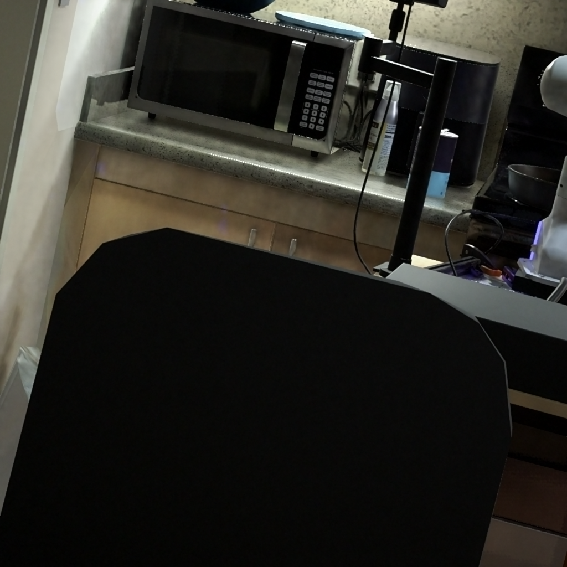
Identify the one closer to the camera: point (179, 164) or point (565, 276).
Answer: The closer one is point (565, 276).
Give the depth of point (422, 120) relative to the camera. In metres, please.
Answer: 4.16 m or so.
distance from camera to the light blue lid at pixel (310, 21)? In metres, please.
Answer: 4.38 m or so.
